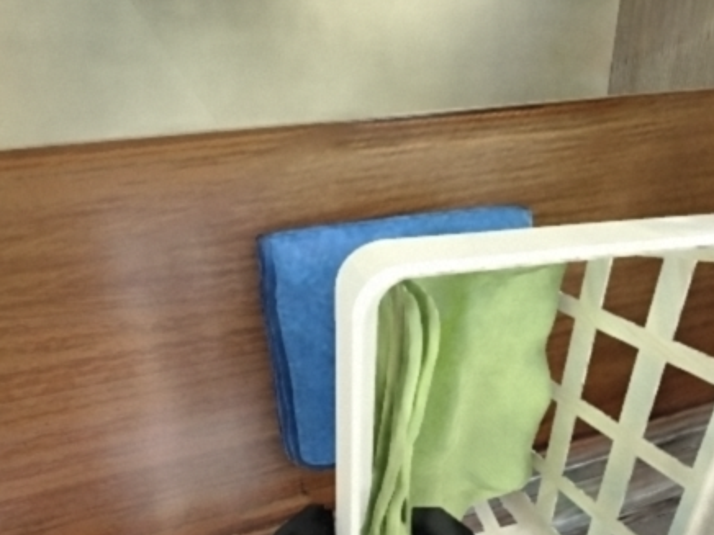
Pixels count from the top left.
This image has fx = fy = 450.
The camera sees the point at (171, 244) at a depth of 0.144 meters.
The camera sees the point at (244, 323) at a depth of 0.162 meters.
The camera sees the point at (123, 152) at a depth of 0.131 meters.
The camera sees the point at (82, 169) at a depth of 0.129 meters.
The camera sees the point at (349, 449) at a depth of 0.066 meters.
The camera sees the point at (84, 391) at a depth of 0.154 meters.
